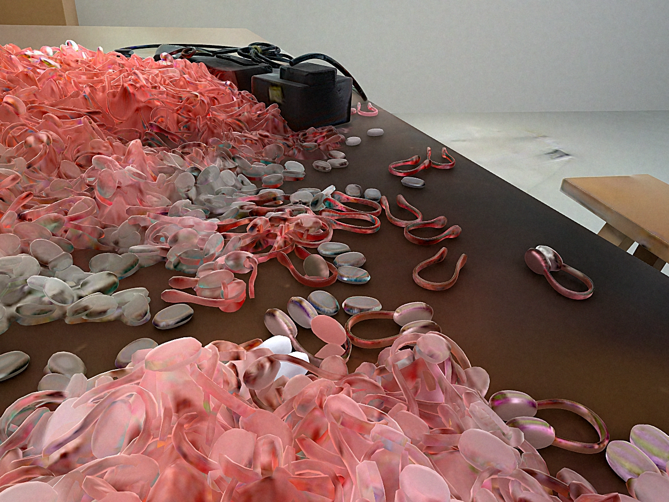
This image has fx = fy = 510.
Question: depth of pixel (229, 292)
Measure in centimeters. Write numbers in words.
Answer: Twenty-three centimetres.

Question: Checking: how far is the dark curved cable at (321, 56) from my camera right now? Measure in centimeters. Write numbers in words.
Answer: Fifty centimetres.

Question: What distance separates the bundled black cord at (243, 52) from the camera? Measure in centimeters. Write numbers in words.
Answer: Fifty-eight centimetres.

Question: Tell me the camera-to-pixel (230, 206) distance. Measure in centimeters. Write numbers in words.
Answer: Thirty-two centimetres.

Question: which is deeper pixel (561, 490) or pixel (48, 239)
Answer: Pixel (48, 239).

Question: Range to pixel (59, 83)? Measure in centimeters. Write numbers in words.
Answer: Thirty-nine centimetres.

